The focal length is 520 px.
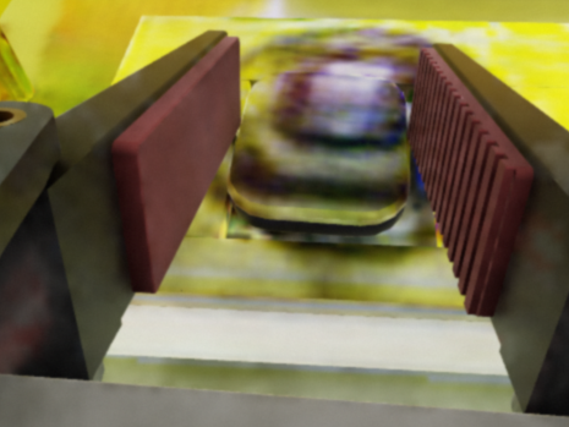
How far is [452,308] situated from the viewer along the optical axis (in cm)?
10.2

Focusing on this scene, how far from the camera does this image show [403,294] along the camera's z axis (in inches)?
4.04

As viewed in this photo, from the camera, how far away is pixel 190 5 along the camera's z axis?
245 millimetres

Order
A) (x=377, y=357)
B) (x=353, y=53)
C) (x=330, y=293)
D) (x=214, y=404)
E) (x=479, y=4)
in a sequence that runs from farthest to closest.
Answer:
(x=479, y=4), (x=353, y=53), (x=377, y=357), (x=330, y=293), (x=214, y=404)

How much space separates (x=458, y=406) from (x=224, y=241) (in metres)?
0.08

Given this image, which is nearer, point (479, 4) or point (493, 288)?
point (493, 288)

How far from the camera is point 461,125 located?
76 mm

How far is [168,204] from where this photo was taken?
7.2 centimetres

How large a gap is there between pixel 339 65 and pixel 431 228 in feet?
0.19

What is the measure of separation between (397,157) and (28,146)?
89mm

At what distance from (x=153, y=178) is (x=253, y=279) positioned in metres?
0.05

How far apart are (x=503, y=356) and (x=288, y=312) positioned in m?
0.06

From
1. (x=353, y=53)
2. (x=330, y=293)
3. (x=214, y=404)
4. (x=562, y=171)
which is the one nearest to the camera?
(x=214, y=404)

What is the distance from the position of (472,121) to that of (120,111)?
1.85 inches

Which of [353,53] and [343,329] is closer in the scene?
[343,329]

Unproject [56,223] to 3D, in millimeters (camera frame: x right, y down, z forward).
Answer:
(-21, 1, 48)

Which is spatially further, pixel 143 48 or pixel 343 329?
pixel 143 48

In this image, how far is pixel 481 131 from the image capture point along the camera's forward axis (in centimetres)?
6.7

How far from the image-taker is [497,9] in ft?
0.78

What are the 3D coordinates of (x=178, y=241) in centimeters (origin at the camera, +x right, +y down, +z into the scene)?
(-1.6, 0.4, 7.8)

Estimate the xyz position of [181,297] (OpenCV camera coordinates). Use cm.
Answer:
(-2.1, 1.8, 10.8)

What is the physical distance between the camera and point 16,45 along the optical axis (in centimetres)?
23.1

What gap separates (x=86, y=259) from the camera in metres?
0.05
